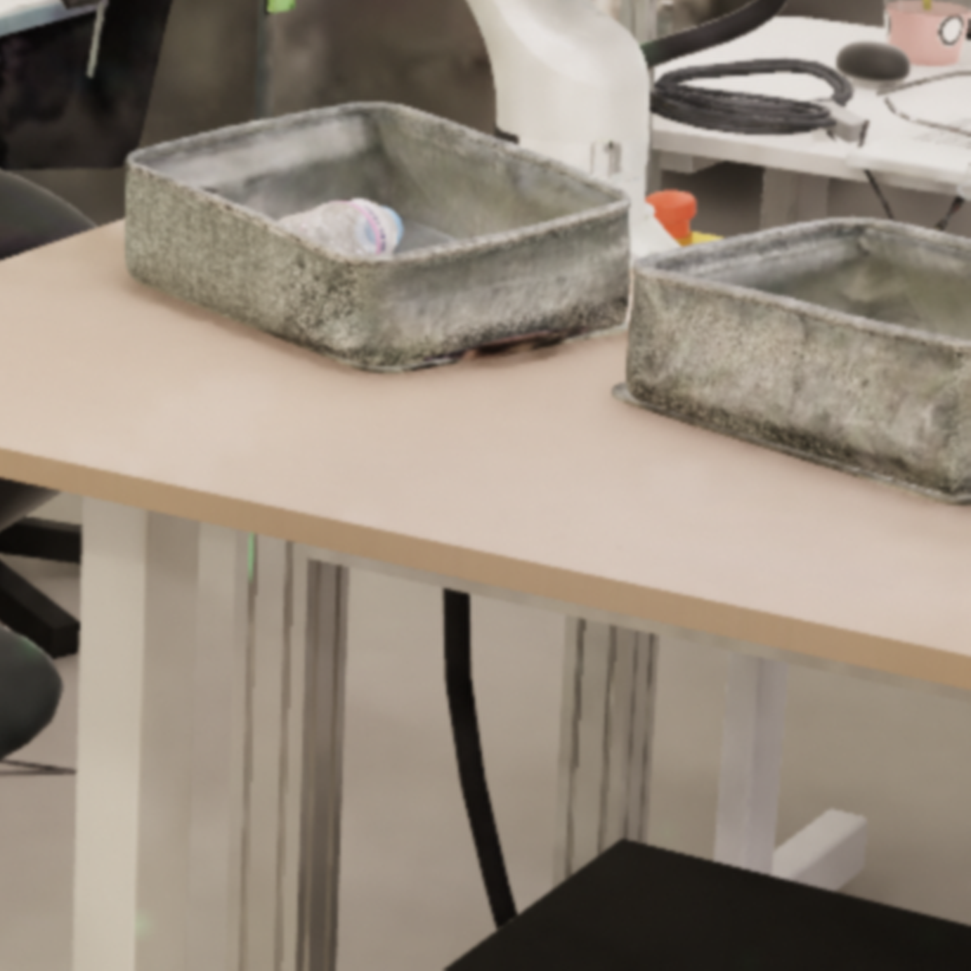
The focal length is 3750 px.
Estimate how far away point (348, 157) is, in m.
2.555
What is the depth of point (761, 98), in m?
3.214
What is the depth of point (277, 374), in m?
2.268
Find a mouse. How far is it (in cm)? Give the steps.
Position in the image: (865, 62)
Edge pixels: (836, 61), (908, 61)
Size in the image = 908 - 836 = 72 px
Actual size ~ 6.7 cm
Depth = focal length * actual size / size in the image = 3750 * 6.7 / 72 = 349.0 cm
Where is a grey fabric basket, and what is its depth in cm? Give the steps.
Position in the image: (464, 197)
Edge pixels: (125, 237), (630, 237)
Size in the image = 630 - 125 = 505 px
Actual size ~ 33.1 cm
Depth = focal length * actual size / size in the image = 3750 * 33.1 / 505 = 245.8 cm
